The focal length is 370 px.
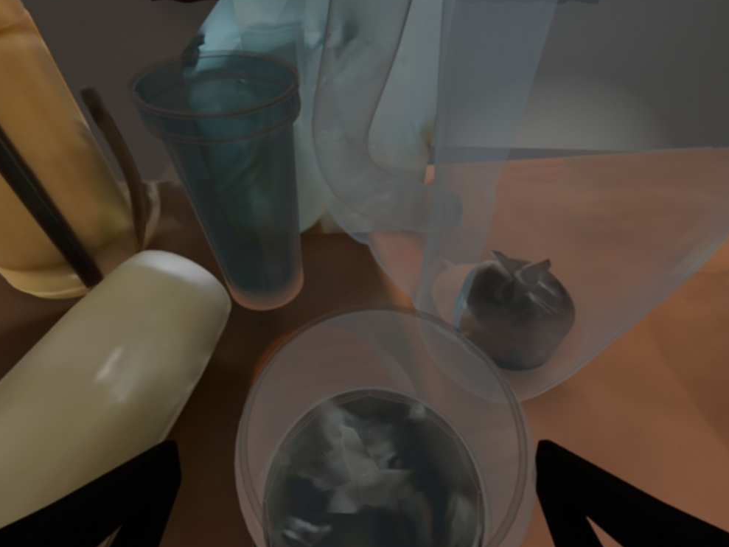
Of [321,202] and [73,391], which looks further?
[321,202]

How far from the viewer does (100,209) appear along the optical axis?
227 millimetres

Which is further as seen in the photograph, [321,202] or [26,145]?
[321,202]

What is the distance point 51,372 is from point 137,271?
0.05 m

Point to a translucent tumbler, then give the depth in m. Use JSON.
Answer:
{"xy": [237, 183], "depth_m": 0.169}

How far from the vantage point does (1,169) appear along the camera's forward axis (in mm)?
178

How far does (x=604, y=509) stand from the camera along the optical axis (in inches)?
3.01

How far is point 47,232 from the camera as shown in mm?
207

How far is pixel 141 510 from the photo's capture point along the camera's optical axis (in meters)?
0.09

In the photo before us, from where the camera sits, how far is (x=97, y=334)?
15.2 cm

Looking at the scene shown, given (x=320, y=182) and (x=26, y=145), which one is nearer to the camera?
(x=26, y=145)

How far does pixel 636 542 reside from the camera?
69 millimetres

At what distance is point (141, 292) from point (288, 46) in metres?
0.14

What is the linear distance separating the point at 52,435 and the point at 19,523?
0.277ft

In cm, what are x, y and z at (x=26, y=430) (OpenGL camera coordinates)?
(-11.4, -5.3, -12.7)

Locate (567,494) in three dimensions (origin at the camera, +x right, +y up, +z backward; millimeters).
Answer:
(49, -53, -89)

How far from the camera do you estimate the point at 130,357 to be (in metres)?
0.15

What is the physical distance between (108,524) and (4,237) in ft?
0.67
